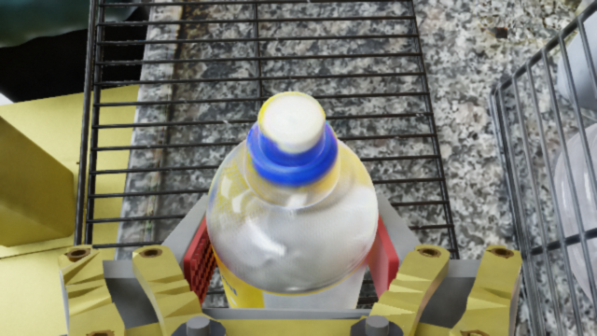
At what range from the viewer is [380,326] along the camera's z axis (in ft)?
0.316

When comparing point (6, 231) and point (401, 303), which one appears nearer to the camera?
point (401, 303)

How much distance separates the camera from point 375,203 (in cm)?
16.5

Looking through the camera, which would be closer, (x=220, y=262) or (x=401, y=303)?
(x=401, y=303)

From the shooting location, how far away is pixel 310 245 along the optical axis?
14.7 centimetres

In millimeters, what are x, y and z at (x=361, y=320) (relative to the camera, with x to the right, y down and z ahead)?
(13, 31, 103)

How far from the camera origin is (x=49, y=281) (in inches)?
37.90

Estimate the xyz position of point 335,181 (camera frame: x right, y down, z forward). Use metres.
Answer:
(0.011, 0.004, 0.146)

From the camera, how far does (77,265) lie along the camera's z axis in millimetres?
129

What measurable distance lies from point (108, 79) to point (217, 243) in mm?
1158

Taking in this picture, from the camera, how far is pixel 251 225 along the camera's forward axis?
0.486 ft

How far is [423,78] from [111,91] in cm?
82.9

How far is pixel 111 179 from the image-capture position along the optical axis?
103.1cm

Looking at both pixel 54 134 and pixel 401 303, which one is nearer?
pixel 401 303

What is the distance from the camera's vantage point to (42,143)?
41.66 inches

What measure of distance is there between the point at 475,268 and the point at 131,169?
0.333 metres

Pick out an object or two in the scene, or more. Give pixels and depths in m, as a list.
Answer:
- black wire rack (419, 54): 0.469 m

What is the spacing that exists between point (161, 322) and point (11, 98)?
126.1 centimetres
